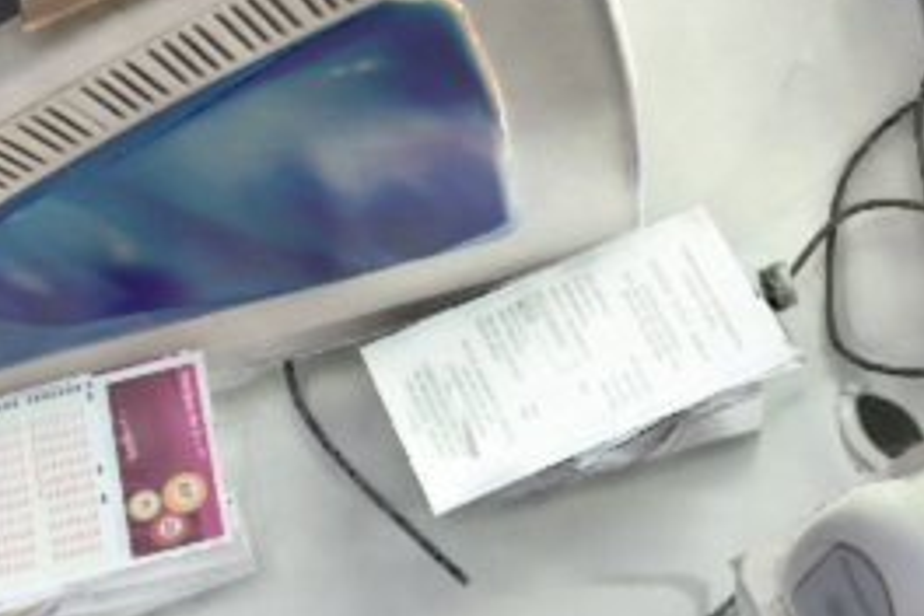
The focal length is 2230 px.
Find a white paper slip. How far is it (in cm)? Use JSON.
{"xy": [673, 292], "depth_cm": 91.9}
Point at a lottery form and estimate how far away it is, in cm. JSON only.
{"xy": [50, 484], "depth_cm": 86.7}
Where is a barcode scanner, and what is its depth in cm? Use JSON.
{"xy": [852, 596], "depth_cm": 68.9}
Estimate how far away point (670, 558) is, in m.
0.918
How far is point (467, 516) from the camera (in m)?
0.931
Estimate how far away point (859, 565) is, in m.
0.689
